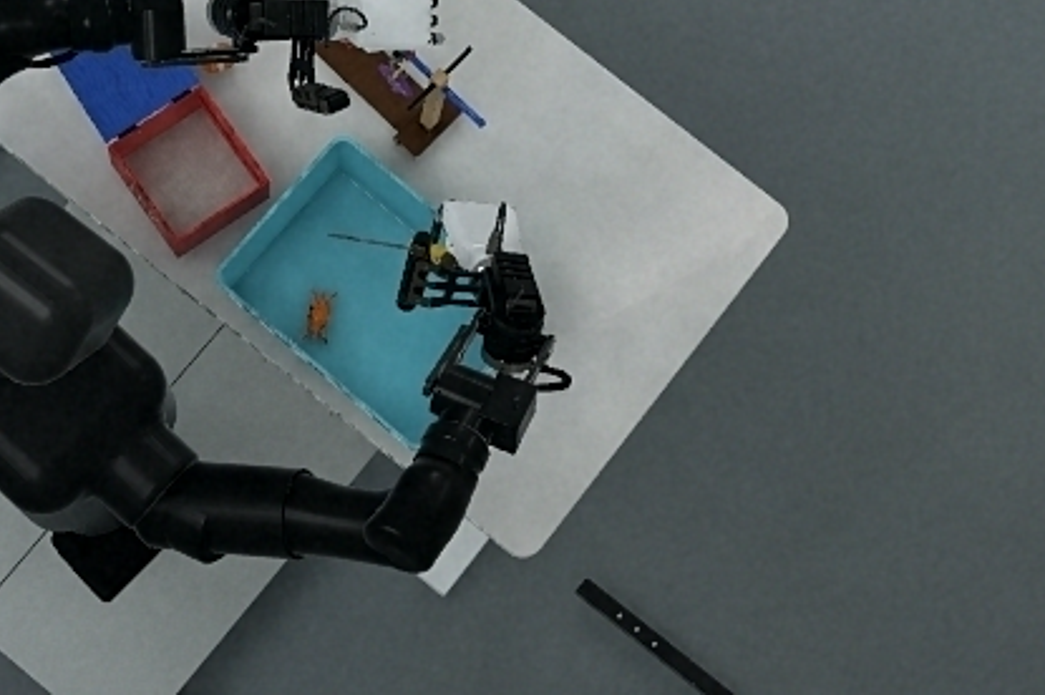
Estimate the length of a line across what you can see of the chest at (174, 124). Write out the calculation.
Physical size ~ 13.7 cm
Edge pixels: (113, 167), (211, 99)
Size in the image = sqrt((211 - 113)**2 + (167 - 99)**2) = 119 px
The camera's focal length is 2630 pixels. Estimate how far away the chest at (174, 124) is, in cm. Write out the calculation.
Distance from the camera = focal length * physical size / size in the image = 2630 * 13.7 / 119 = 302.8 cm
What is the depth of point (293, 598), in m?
3.700
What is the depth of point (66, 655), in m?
3.543
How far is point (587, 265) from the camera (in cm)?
312.3
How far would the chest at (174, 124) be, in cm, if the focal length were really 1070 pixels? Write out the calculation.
Distance from the camera = focal length * physical size / size in the image = 1070 * 13.7 / 119 = 123.2 cm
